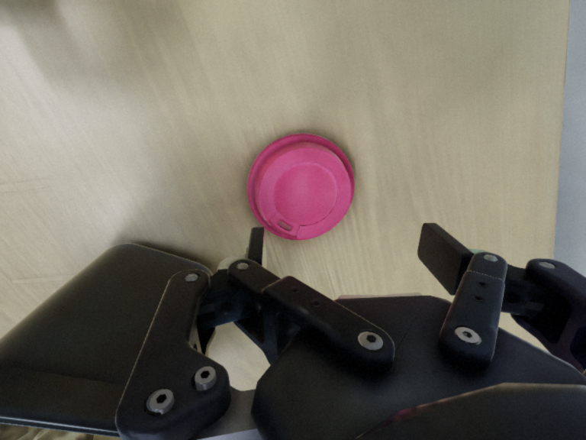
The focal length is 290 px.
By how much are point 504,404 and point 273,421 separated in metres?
0.044

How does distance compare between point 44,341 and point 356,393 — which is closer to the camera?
point 356,393

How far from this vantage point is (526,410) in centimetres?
3.6

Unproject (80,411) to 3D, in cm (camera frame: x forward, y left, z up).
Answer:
(11.6, 8.6, -7.7)

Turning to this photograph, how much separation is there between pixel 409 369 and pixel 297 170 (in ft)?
0.588

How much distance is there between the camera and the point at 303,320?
8.1 centimetres

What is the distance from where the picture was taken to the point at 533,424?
34 mm

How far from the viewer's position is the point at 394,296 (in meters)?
0.099

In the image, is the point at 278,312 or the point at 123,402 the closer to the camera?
the point at 123,402

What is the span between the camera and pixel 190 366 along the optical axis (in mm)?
71

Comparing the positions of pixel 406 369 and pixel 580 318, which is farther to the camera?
pixel 580 318

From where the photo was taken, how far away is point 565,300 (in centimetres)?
10.7

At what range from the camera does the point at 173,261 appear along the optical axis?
0.250 m

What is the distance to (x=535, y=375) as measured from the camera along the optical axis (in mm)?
70

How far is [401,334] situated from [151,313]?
0.163m

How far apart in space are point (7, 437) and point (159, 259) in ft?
0.428

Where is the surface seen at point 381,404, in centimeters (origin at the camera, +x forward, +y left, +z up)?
(6.3, -1.9, -4.1)
